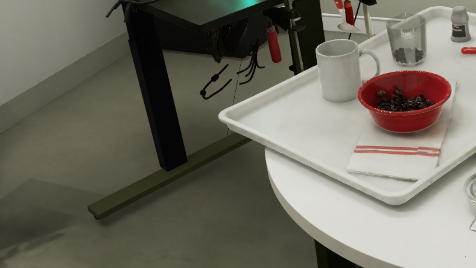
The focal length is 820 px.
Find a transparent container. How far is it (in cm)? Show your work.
Location: (408, 38)
Opposite edges: (388, 38), (426, 38)
Span in pixels = 426 - 388 = 38 px
Actual span ~ 7.6 cm
Distance = focal length * actual span / span in pixels = 820 * 7.6 / 38 = 164.0 cm
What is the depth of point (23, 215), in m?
2.675
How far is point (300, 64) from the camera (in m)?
1.698
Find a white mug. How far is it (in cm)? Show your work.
Location: (335, 79)
Opposite edges: (345, 39), (353, 100)
Span in pixels = sqrt((353 - 345)**2 + (100 - 39)**2) = 62 px
Actual span ~ 11.9 cm
Distance = focal length * actual span / span in pixels = 820 * 11.9 / 62 = 157.4 cm
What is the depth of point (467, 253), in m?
1.106
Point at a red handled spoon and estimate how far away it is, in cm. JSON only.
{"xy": [353, 29], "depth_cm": 148.0}
